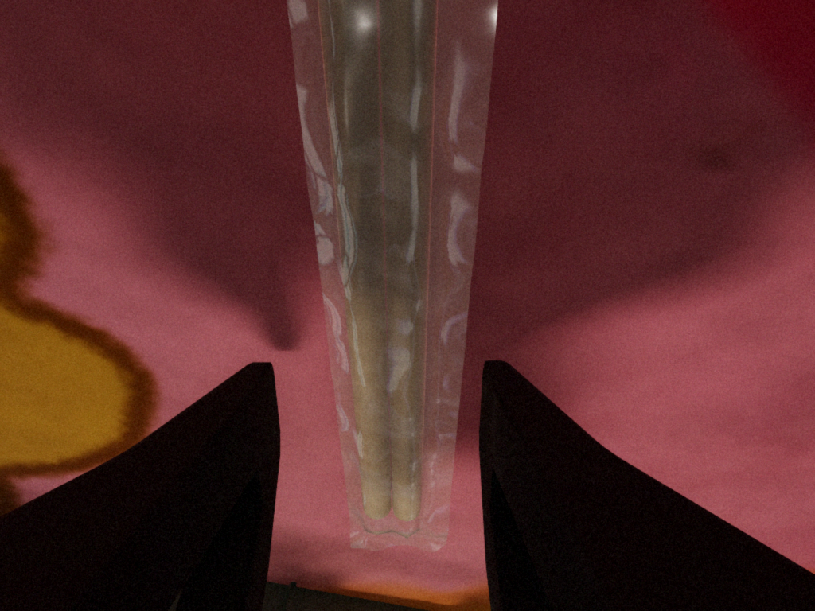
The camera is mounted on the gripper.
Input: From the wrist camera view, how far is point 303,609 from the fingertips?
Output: 9.7 cm
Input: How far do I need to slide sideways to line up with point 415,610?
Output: right 0.6 cm
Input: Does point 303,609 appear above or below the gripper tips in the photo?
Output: below
